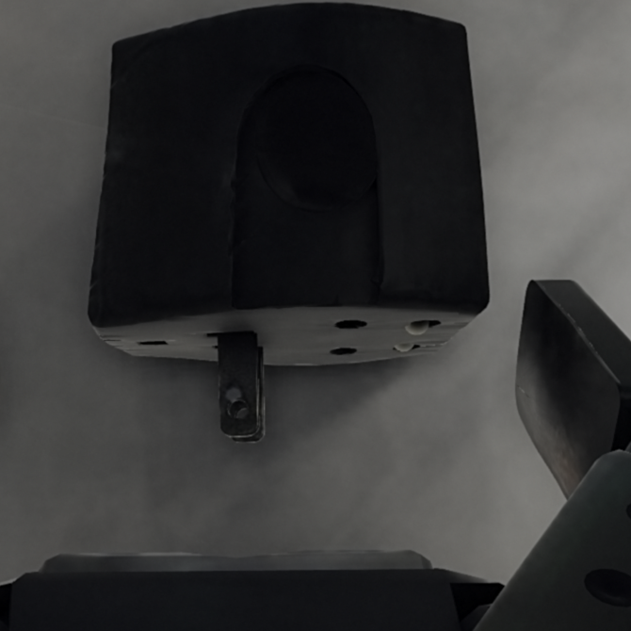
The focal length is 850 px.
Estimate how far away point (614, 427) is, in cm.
9.2
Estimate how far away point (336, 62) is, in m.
0.131
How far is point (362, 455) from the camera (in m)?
0.166
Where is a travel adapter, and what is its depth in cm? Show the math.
Location: (359, 132)
Edge pixels: (96, 233), (484, 209)
Apparent size = sqrt((484 - 96)**2 + (233 - 209)**2) = 389 px
Physical size ~ 6.0 cm
Distance from the camera = focal length * physical size / apparent size = 850 * 6.0 / 389 = 13.1 cm
